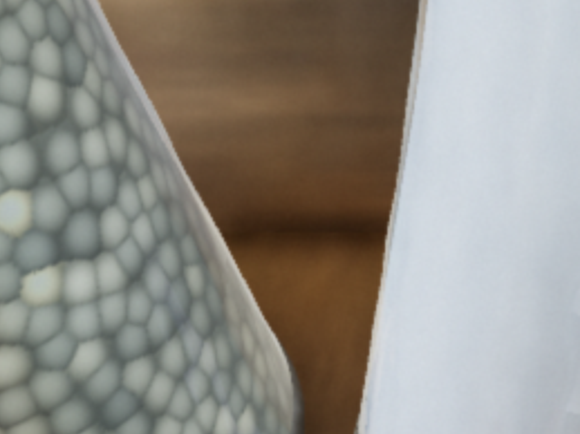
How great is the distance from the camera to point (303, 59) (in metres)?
0.148

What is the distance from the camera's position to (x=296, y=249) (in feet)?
0.534

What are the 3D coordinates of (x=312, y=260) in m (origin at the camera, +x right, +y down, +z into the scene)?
(0.003, 0.007, 0.160)

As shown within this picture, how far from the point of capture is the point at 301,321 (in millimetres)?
149

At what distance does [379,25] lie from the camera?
14.2 centimetres

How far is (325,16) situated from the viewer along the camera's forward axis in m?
0.143

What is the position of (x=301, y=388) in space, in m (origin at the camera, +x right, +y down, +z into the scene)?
(0.002, 0.022, 0.138)

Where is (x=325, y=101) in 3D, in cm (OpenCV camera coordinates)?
(0.5, -1.6, 15.1)

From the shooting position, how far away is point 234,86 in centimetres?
15.3

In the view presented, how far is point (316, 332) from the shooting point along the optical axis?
0.147m

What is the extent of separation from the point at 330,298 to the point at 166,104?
0.123ft

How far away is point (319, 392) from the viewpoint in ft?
0.451

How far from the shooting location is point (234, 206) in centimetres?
16.6
